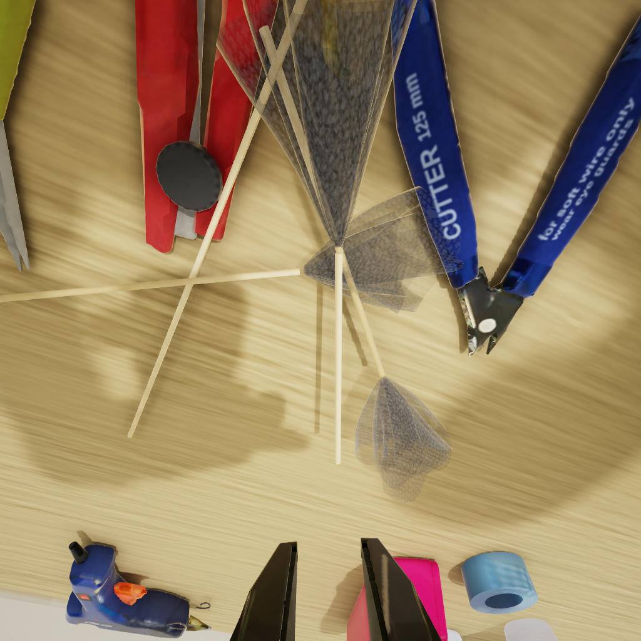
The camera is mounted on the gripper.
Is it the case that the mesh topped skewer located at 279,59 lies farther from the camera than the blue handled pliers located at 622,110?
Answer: Nope.
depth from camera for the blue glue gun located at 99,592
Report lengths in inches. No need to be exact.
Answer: Its depth is about 11 inches.
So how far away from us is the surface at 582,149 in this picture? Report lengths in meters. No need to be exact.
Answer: I'd estimate 0.11 meters.
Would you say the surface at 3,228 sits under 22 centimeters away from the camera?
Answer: Yep.
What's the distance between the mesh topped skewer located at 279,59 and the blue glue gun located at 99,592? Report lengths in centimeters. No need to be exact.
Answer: About 41 centimeters apart.
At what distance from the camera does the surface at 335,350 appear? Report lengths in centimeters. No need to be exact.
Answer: Around 14 centimeters.
